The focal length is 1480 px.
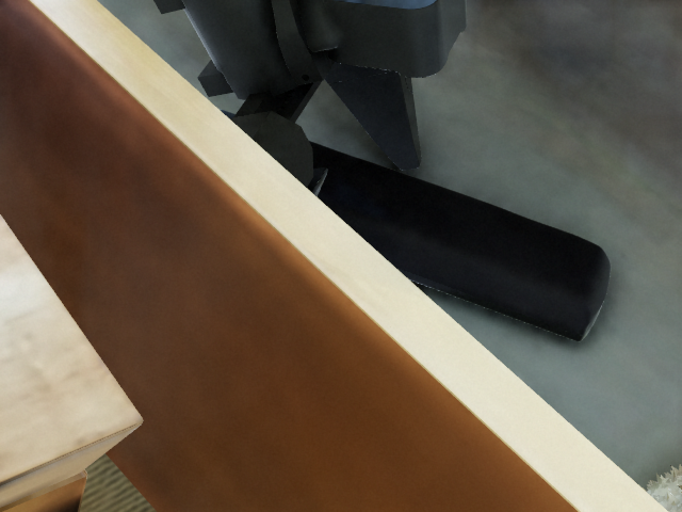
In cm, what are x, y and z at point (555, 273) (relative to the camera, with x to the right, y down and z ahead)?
(9.2, 0.7, 62.9)

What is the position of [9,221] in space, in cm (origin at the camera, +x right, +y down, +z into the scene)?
(-12.5, -1.3, 55.7)

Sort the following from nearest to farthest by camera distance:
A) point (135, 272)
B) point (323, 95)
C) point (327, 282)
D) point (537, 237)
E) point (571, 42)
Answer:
point (327, 282) < point (135, 272) < point (537, 237) < point (323, 95) < point (571, 42)

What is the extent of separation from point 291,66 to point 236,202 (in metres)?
0.174

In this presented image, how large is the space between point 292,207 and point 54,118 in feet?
0.362

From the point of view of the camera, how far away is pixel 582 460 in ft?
1.204

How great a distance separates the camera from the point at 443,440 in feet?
1.263

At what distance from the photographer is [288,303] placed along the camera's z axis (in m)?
0.417

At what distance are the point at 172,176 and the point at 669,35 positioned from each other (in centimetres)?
43.0

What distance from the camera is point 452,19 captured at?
1.868 ft

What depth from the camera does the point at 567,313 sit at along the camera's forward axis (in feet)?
2.054

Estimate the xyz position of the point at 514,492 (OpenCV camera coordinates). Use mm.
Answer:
(43, 59, 370)

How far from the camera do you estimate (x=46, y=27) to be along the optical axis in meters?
0.459

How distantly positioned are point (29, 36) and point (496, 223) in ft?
0.812

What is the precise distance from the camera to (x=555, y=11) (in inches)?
31.30

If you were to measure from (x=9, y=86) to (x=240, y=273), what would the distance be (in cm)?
12.5

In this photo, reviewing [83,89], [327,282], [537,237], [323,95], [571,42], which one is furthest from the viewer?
[571,42]

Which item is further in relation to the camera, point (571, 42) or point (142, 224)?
point (571, 42)

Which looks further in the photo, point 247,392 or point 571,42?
point 571,42

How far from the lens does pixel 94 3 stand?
47.1 centimetres

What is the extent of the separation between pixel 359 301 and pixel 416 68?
0.194 m

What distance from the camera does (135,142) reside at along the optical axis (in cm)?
44.6

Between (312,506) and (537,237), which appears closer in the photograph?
(312,506)
